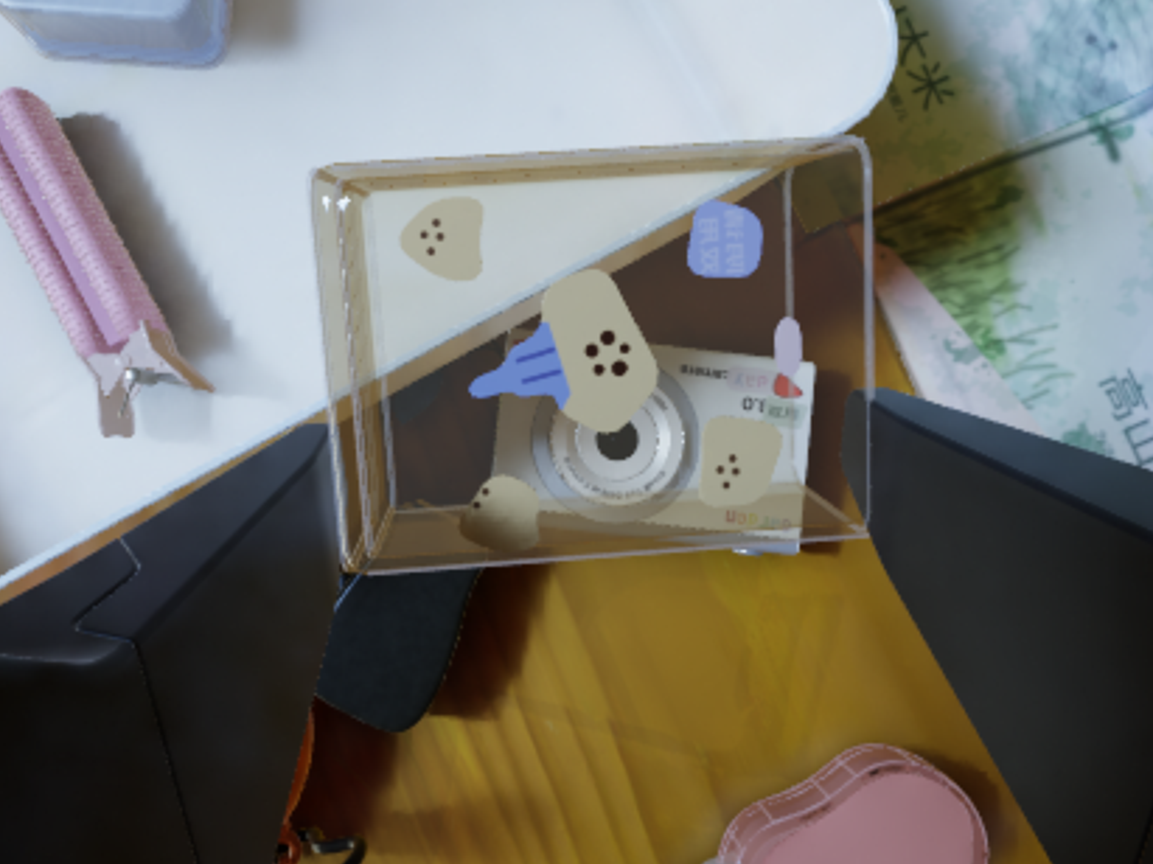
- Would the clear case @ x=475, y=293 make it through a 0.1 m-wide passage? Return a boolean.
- true
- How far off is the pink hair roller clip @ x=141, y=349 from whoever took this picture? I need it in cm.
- I'd estimate 25.7 cm.
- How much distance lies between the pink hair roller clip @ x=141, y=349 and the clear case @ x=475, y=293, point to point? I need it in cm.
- Straight line: 18.5 cm.
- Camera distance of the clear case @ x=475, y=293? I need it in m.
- About 0.099 m from the camera.
